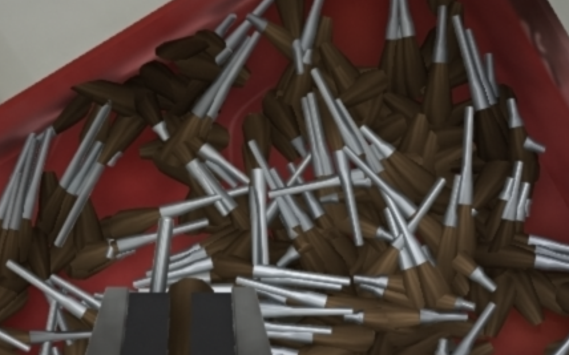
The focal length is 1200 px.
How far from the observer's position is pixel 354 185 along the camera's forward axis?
0.380 m

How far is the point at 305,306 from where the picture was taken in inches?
14.85

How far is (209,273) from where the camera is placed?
0.383 meters

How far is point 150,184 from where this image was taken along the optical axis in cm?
40.1

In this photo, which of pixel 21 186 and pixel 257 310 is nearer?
pixel 257 310

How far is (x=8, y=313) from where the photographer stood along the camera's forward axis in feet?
1.283

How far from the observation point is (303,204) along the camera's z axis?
38.8 centimetres

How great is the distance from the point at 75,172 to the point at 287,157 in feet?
0.229

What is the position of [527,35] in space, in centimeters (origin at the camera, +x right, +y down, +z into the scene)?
(7.2, -4.2, 36.5)

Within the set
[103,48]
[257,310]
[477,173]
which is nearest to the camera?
[257,310]

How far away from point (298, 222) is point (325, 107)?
0.125 ft

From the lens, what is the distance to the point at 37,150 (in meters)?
0.405

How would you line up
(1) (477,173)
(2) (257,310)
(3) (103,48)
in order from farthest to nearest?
(1) (477,173) → (3) (103,48) → (2) (257,310)

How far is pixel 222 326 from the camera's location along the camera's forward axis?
0.210m

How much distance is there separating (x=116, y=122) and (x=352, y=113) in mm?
78

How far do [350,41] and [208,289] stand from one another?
192 millimetres

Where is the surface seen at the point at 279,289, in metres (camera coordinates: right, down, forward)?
(-0.001, 0.035, 0.377)

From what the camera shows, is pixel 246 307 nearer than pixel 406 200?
Yes

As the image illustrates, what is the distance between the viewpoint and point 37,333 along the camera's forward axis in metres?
0.382

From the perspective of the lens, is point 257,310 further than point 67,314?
No

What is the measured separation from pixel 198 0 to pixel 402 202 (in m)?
0.088

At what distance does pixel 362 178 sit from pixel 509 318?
0.216ft

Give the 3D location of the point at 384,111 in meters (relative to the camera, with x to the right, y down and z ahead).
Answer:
(0.032, -0.021, 0.392)
